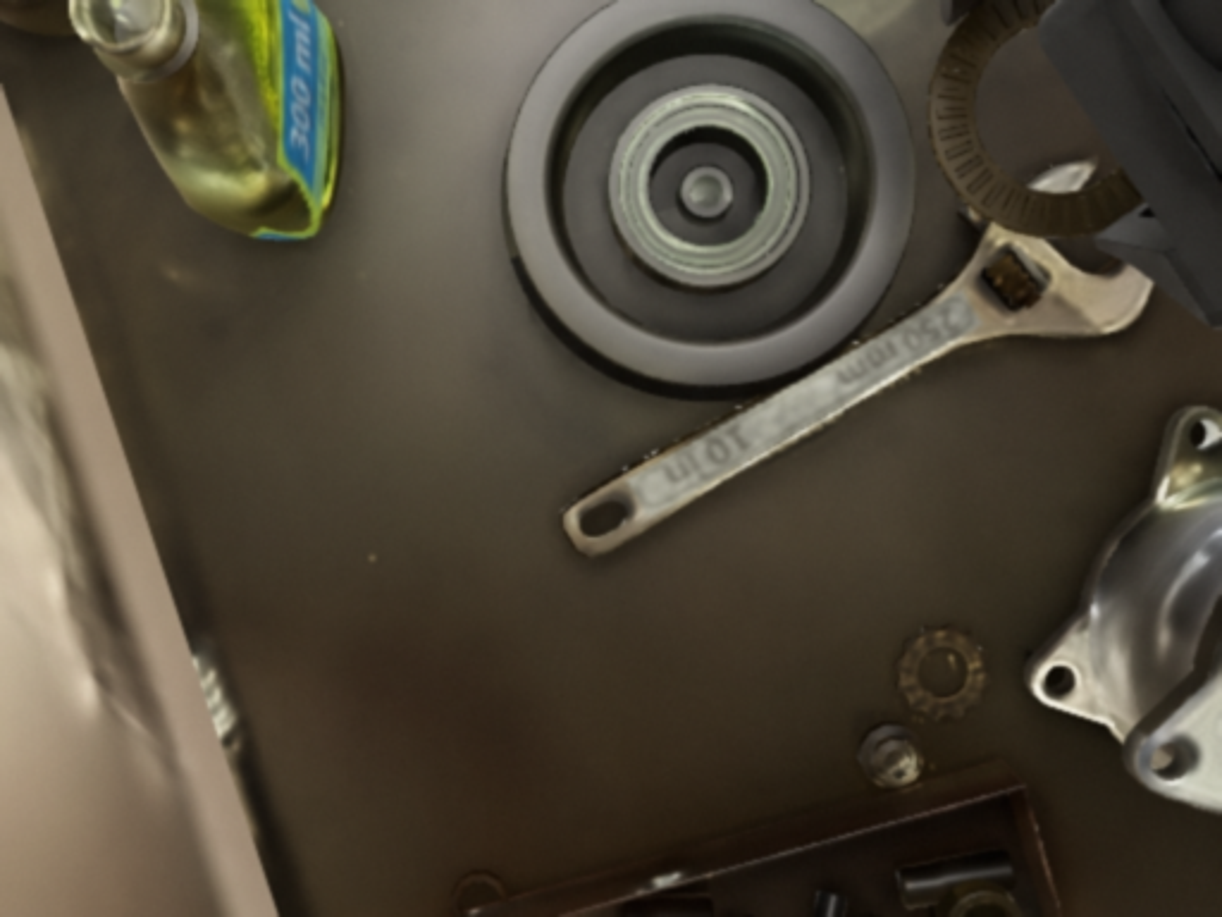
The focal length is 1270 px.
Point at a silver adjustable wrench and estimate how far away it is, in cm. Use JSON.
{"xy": [671, 471], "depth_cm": 45.9}
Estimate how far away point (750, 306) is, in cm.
44.7
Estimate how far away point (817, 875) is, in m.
0.474
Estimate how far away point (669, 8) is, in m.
0.407
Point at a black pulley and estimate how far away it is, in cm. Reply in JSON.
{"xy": [690, 168], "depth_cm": 44.7}
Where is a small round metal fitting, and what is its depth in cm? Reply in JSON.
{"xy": [886, 753], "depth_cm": 46.0}
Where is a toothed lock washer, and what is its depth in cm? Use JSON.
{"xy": [917, 693], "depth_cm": 46.8}
